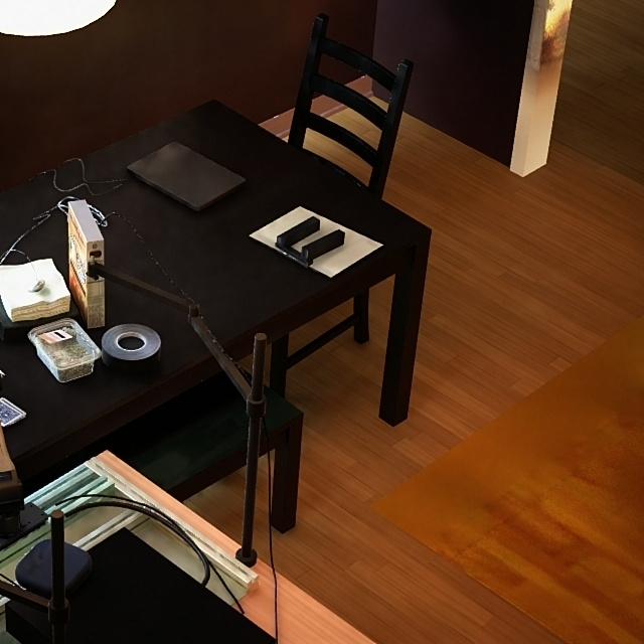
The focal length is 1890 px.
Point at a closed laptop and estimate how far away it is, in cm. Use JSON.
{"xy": [208, 184], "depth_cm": 565.0}
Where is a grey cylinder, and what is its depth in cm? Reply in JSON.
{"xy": [148, 363], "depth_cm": 495.3}
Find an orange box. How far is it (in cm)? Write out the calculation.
Position in the image: (88, 245)
Opposite edges: (85, 199), (87, 329)
Span in pixels = sqrt((87 - 85)**2 + (329 - 199)**2) = 130 px
Physical span ~ 34.7 cm
Distance from the camera = focal length * physical span / span in pixels = 1890 * 34.7 / 130 = 504.5 cm
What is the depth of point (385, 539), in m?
5.579
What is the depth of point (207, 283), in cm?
529.0
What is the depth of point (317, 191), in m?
5.693
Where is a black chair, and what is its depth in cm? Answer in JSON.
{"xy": [312, 60], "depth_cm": 600.6}
